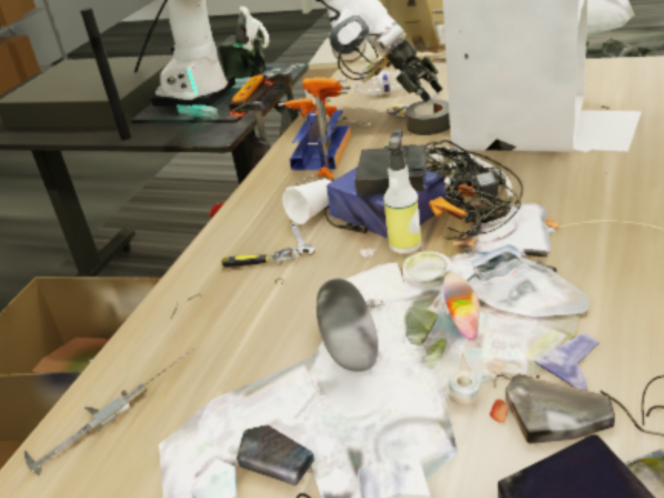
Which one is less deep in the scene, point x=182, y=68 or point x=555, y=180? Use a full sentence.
When point x=182, y=68 and point x=555, y=180 are compared by distance to the camera, the closer is point x=555, y=180.
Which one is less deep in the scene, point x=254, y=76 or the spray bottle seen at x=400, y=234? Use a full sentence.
When point x=254, y=76 and the spray bottle seen at x=400, y=234 are compared by distance to the camera, the closer is the spray bottle seen at x=400, y=234.
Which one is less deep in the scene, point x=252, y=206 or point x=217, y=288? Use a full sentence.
When point x=252, y=206 and point x=217, y=288 are compared by distance to the camera, the closer is point x=217, y=288.
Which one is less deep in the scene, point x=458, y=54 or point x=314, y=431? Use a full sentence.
When point x=458, y=54 and point x=314, y=431 are compared by distance to the camera, the closer is point x=314, y=431.
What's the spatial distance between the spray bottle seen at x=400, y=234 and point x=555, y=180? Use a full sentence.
The Euclidean distance from the spray bottle seen at x=400, y=234 to point x=555, y=180 measures 0.43 m.
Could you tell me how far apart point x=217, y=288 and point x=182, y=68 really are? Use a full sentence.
From point x=217, y=288 to point x=182, y=68 it is 0.86 m.
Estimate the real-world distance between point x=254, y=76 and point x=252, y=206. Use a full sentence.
The segment joining point x=254, y=76 and point x=252, y=206 has a length of 0.69 m.
